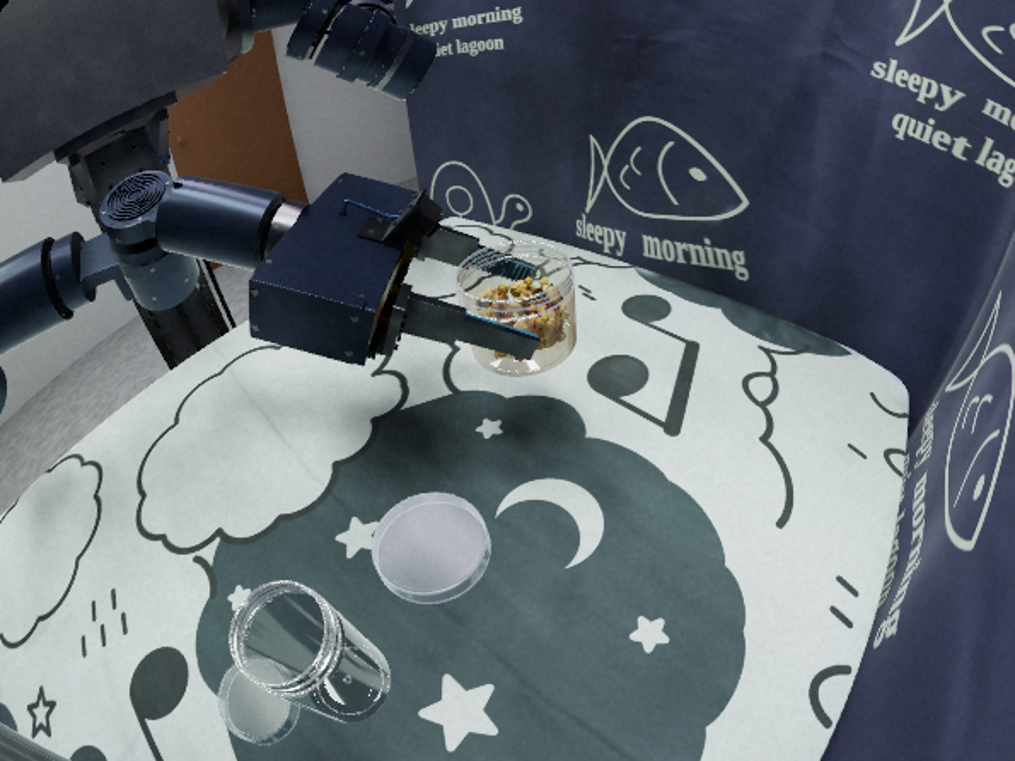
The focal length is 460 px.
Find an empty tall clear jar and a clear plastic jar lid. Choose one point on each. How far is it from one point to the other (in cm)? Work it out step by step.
Empty tall clear jar: pixel (289, 623), depth ≈ 22.5 cm
Clear plastic jar lid: pixel (430, 529), depth ≈ 31.2 cm
Offset across the image ≈ 8.3 cm
Depth offset = 31.2 - 22.5 = 8.7 cm
Straight-line distance = √(offset across the image² + depth offset²) = √(8.3² + 8.7²) = 12.0 cm
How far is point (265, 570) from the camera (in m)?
0.30
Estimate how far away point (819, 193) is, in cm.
40.1
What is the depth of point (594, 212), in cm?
58.6
